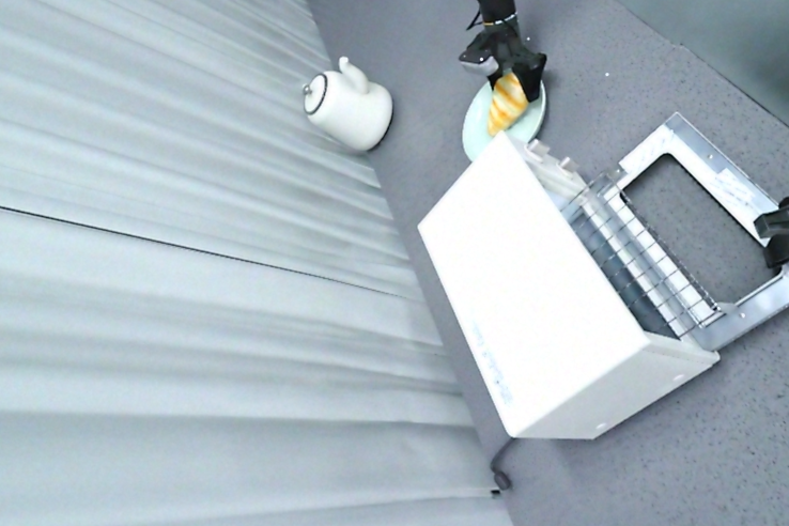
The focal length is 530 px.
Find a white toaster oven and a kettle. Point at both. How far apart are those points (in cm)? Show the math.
White toaster oven: pixel (539, 274), depth ~ 62.8 cm
Kettle: pixel (345, 97), depth ~ 125.5 cm
Gap in the image plane ~ 48.8 cm
Depth gap = 125.5 - 62.8 = 62.7 cm
Distance = sqrt(gap in the image plane**2 + depth gap**2) = sqrt(48.8**2 + 62.7**2) = 79.5 cm
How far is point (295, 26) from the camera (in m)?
1.799
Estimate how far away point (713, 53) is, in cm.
158.0
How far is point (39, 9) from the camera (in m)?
0.998
